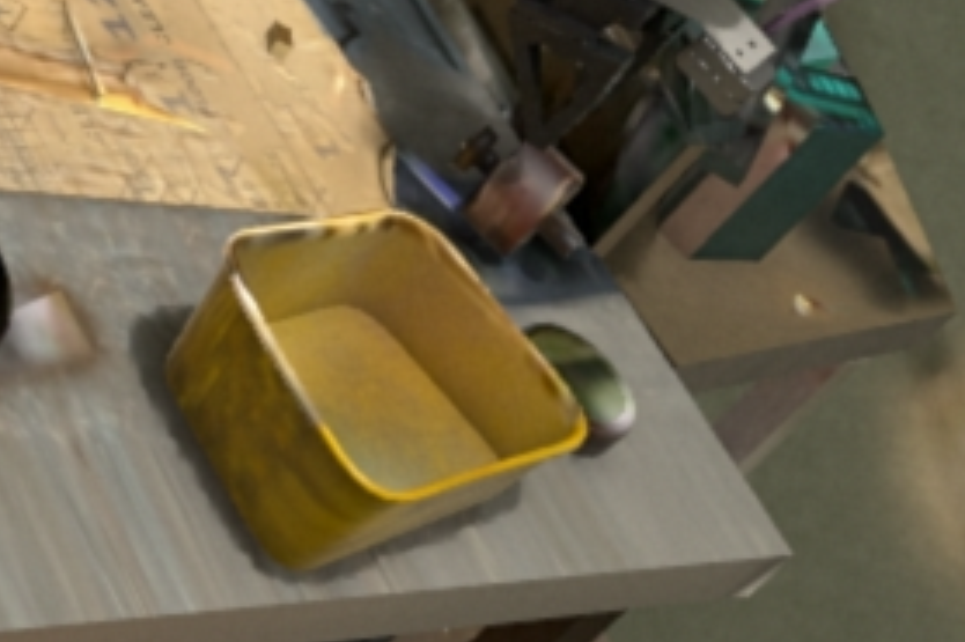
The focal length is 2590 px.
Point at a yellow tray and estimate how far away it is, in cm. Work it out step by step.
Location: (418, 397)
Opposite edges: (276, 225), (442, 516)
Span in the image = √((442 - 276)² + (516 - 225)²) = 335 px
Physical span ≈ 15.6 cm
Distance from the camera = focal length × physical span / span in the image = 2590 × 15.6 / 335 = 120.6 cm
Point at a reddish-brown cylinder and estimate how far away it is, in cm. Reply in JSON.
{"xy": [518, 209], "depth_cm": 142.5}
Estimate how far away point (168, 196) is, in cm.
131.0
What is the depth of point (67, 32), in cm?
136.6
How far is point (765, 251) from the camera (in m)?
1.73
